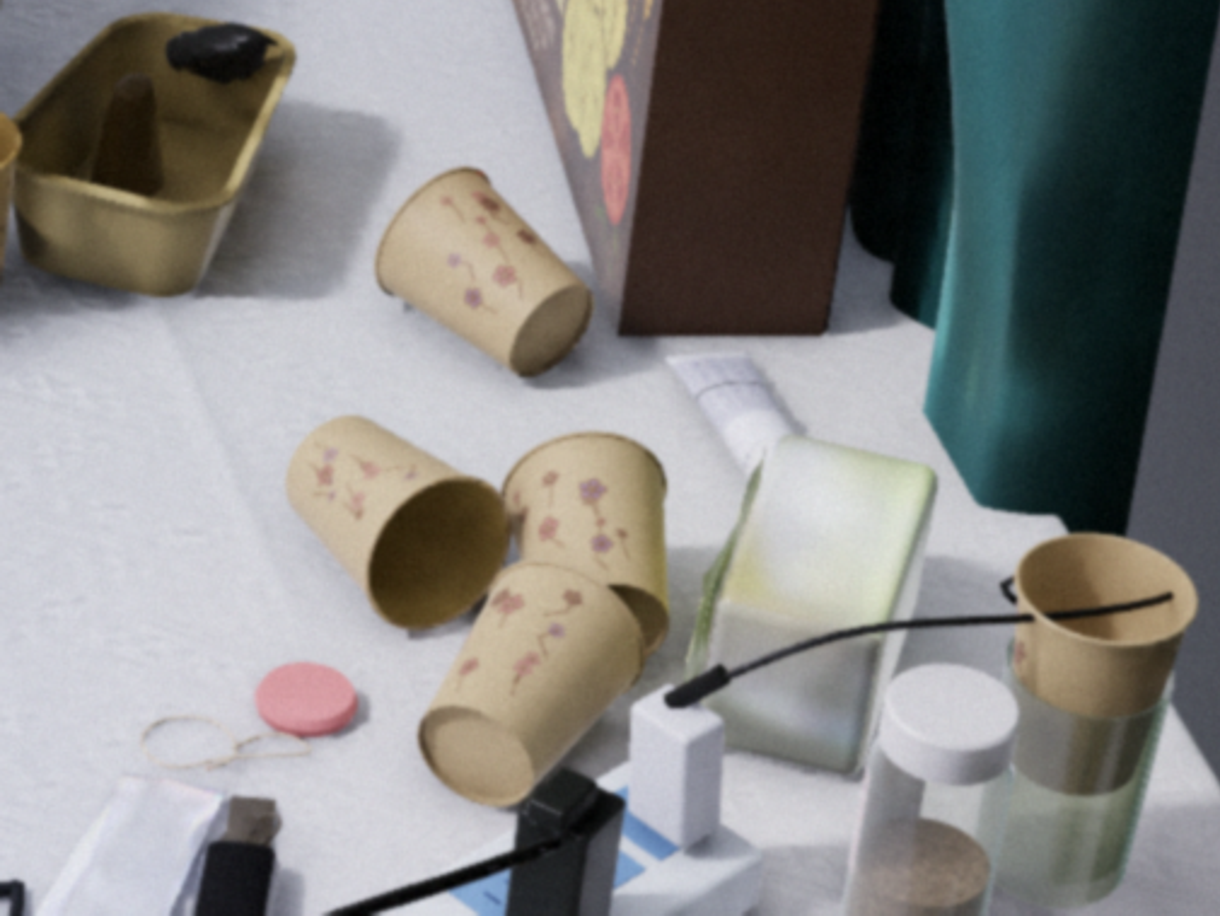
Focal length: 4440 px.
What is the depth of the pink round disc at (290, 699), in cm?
178.5
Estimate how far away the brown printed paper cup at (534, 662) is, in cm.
175.9
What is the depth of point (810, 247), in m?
2.050
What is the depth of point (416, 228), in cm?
201.0
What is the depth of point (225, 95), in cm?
214.2
